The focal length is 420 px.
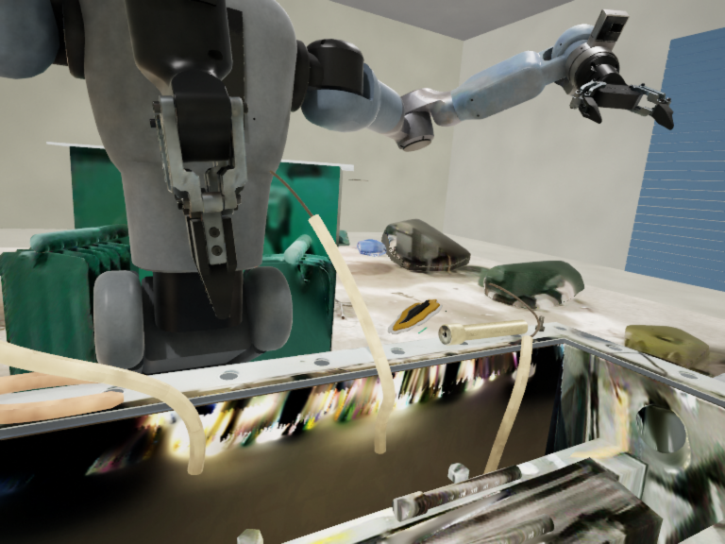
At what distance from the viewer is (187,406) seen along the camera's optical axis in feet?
0.95

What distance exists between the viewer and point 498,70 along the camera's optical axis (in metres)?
0.87

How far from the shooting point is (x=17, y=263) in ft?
3.21

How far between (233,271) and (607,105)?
693mm

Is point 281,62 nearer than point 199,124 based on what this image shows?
No

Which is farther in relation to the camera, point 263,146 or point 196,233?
point 263,146

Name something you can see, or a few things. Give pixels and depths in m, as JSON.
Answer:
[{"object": "cream curved wire", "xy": [190, 413], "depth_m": 0.292}, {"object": "orange handled pliers", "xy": [98, 403], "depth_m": 0.276}, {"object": "brass stud", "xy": [511, 327], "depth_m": 0.480}, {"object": "grey rectangular metal housing", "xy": [191, 389], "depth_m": 0.319}, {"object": "mottled metallic rod", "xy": [464, 488], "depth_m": 0.348}]

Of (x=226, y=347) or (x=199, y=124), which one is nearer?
(x=199, y=124)

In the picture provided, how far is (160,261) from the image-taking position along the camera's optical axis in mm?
541

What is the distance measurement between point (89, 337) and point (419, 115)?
0.94 meters

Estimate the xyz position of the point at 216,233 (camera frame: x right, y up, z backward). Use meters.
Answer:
(-0.078, 0.021, -0.228)

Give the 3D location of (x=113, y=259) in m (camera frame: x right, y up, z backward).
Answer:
(-0.650, 0.033, -1.107)

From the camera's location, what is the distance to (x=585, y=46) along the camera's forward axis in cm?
75.5

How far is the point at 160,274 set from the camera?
23.04 inches

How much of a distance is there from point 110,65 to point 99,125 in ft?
0.24

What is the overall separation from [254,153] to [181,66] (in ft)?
1.17

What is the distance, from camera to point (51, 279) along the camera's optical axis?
0.98m

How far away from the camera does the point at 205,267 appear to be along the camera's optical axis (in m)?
0.23
